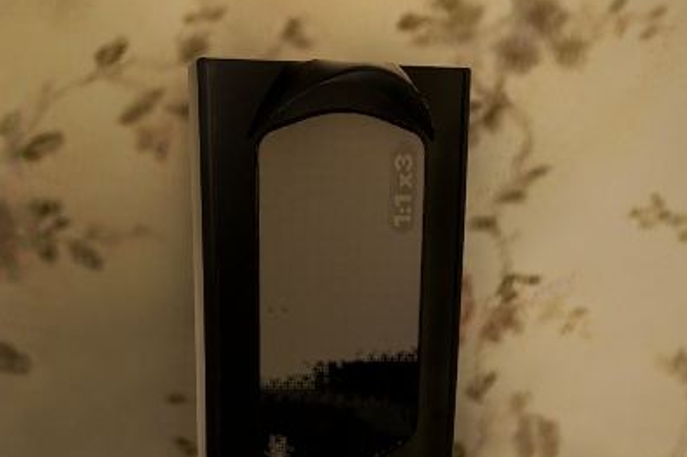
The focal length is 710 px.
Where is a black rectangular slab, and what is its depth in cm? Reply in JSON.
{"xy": [317, 146], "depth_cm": 14.3}
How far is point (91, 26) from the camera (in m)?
0.194
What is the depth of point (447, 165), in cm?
15.2
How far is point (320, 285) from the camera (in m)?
0.148
